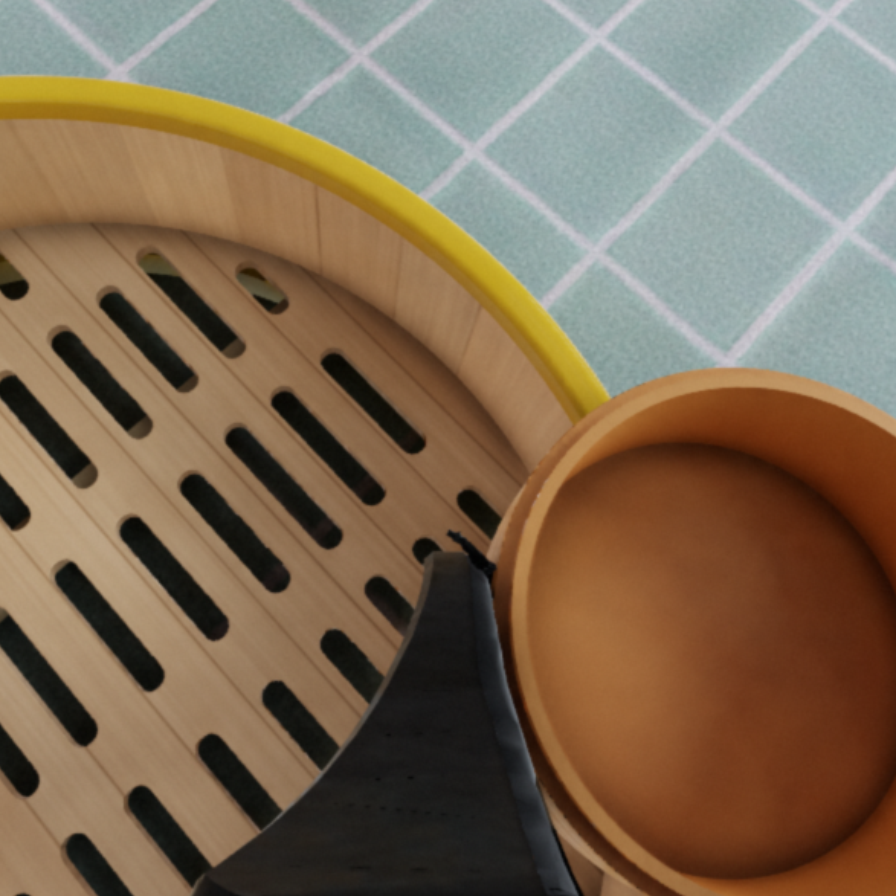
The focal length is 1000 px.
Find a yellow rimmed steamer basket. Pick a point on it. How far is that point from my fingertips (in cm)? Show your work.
Where the fingertips would meet: at (723, 608), depth ≈ 12.5 cm
Yellow rimmed steamer basket: at (351, 287), depth ≈ 20.9 cm
Forward = object depth − fingertip depth = 20.9 − 12.5 = 8.4 cm
Right of the fingertips ≈ -4.9 cm
Down from the fingertips ≈ -4.4 cm
Total distance = √(forward² + right² + down²) = √(8.4² + (-4.9)² + (-4.4)²) = 10.7 cm
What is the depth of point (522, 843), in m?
0.061
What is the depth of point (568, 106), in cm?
25.0
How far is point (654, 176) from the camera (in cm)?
24.4
